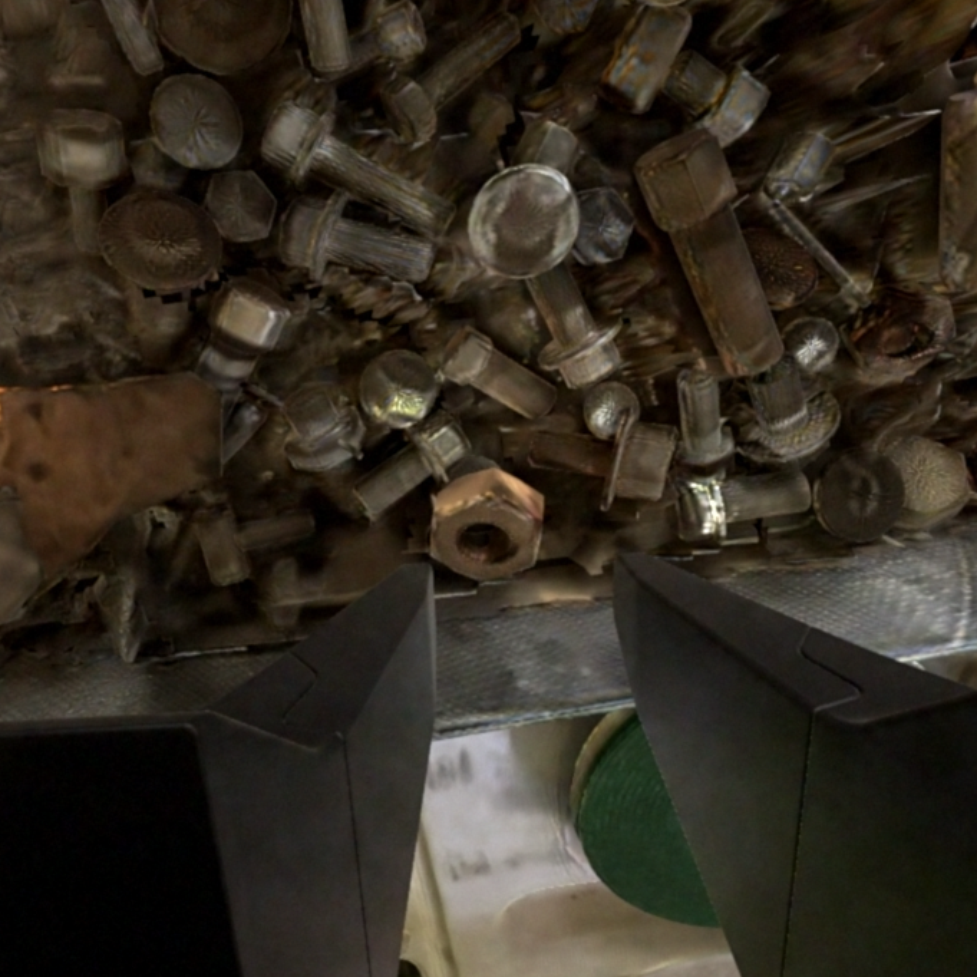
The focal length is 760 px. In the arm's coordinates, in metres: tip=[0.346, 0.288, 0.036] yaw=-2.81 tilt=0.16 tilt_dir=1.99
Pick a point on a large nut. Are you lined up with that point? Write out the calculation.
Large nut: pixel (459, 499)
Where the gripper would land: (509, 513)
Error right in the image ≈ -0.008 m
Error up in the image ≈ 0.002 m
Image right, in the arm's axes = (cos(yaw), sin(yaw)) = (cos(-2.81), sin(-2.81)) = (-0.946, -0.326)
Image up, in the arm's axes = (-sin(yaw), cos(yaw)) = (0.326, -0.946)
Move = error right × image right + error up × image up = -0.008 × (-0.946, -0.326) + 0.002 × (0.326, -0.946) = (0.008, 0.001) m
Target = tip + move = (0.346, 0.288) + (0.008, 0.001) = (0.354, 0.289) m
Distance to move = √(0.008² + 0.001²) = 0.008 m
Lined up (within 0.02 m)? 0.008 < 0.02, so yes
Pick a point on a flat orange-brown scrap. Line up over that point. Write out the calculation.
Flat orange-brown scrap: pixel (99, 436)
Where the gripper would land: (509, 513)
Error right in the image ≈ -0.070 m
Error up in the image ≈ 0.014 m
Image right, in the arm's axes = (cos(yaw), sin(yaw)) = (cos(-2.81), sin(-2.81)) = (-0.946, -0.326)
Image up, in the arm's axes = (-sin(yaw), cos(yaw)) = (0.326, -0.946)
Move = error right × image right + error up × image up = -0.070 × (-0.946, -0.326) + 0.014 × (0.326, -0.946) = (0.071, 0.010) m
Target = tip + move = (0.346, 0.288) + (0.071, 0.010) = (0.417, 0.298) m
Distance to move = √(0.071² + 0.010²) = 0.072 m
Lined up before the move (within 0.02 m)? 0.072 ≥ 0.02, so no
